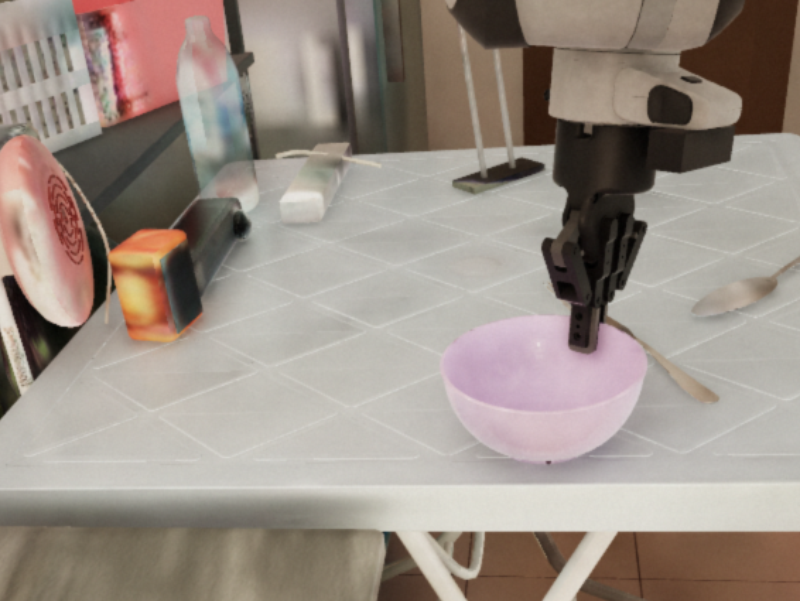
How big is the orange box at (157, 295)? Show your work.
Actual span ≈ 11.1 cm
Opposite edges: (143, 229), (168, 341)
Span in the image = √((168 − 143)² + (341 − 229)²) = 115 px
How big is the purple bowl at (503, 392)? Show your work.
Actual span ≈ 13.6 cm
Opposite edges: (445, 388), (641, 388)
Span in the image = 641 − 445 = 196 px
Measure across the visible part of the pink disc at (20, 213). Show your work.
Actual span ≈ 15.1 cm
Opposite edges: (0, 150), (55, 323)
Span in the image = √((55 − 0)² + (323 − 150)²) = 182 px
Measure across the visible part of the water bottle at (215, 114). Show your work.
Actual span ≈ 7.3 cm
Opposite edges: (183, 120), (244, 109)
Span in the image = √((244 − 183)² + (120 − 109)²) = 62 px
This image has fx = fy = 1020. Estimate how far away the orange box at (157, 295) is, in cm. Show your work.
Depth = focal length × actual span ÷ span in the image = 1020 × 11.1 ÷ 115 = 98.5 cm
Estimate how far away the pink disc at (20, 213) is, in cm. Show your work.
Depth = focal length × actual span ÷ span in the image = 1020 × 15.1 ÷ 182 = 84.6 cm
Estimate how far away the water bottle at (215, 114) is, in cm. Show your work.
Depth = focal length × actual span ÷ span in the image = 1020 × 7.3 ÷ 62 = 120.1 cm
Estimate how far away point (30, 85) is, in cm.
118.5
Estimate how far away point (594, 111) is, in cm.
70.0
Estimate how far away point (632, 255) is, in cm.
80.5
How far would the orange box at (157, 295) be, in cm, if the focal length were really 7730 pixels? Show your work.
Depth = focal length × actual span ÷ span in the image = 7730 × 11.1 ÷ 115 = 746.1 cm
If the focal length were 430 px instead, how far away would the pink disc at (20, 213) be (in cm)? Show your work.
Depth = focal length × actual span ÷ span in the image = 430 × 15.1 ÷ 182 = 35.7 cm
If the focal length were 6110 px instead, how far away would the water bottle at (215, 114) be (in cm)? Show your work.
Depth = focal length × actual span ÷ span in the image = 6110 × 7.3 ÷ 62 = 719.4 cm
